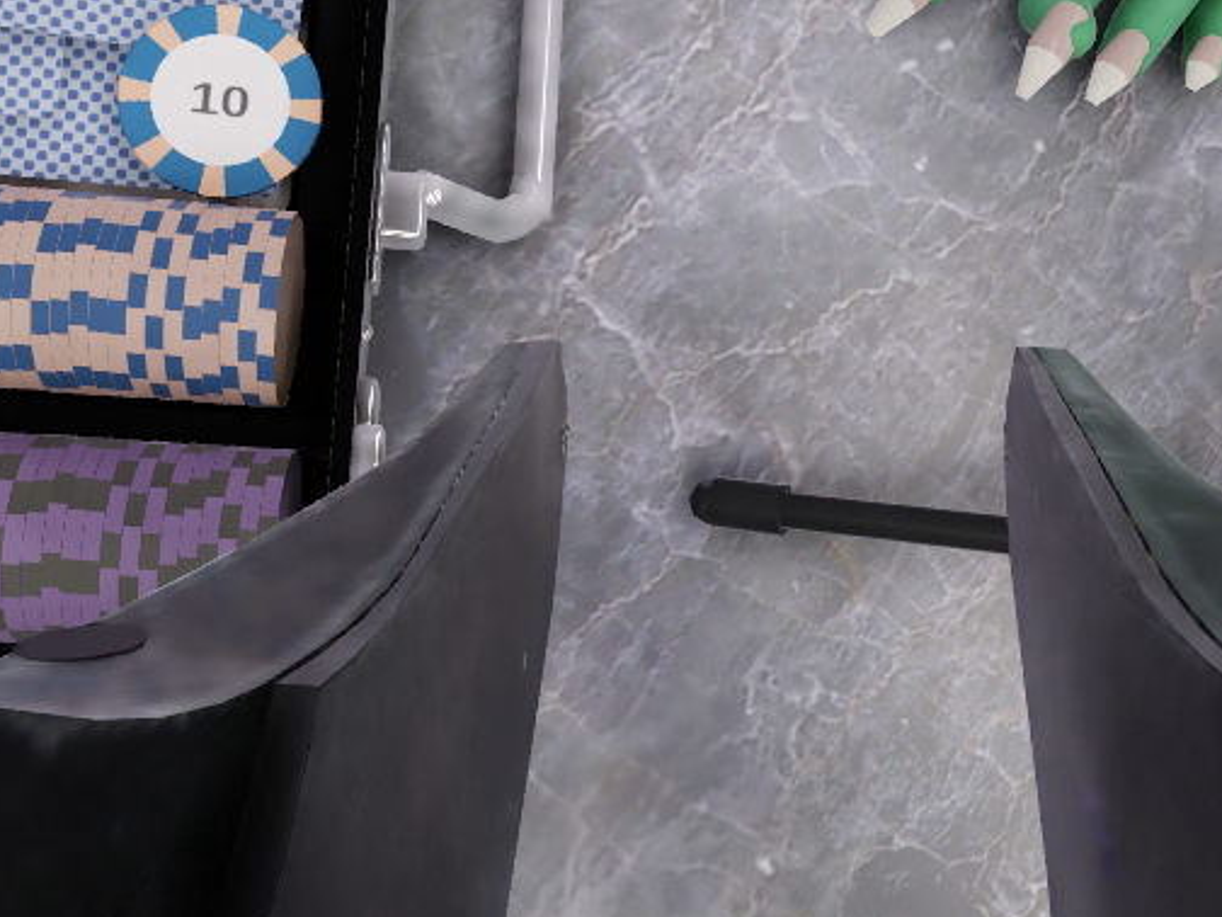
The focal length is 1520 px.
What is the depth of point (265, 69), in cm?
30.5
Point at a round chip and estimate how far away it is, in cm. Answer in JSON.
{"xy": [209, 129], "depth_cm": 30.2}
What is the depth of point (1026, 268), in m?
0.359
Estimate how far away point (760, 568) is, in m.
0.338
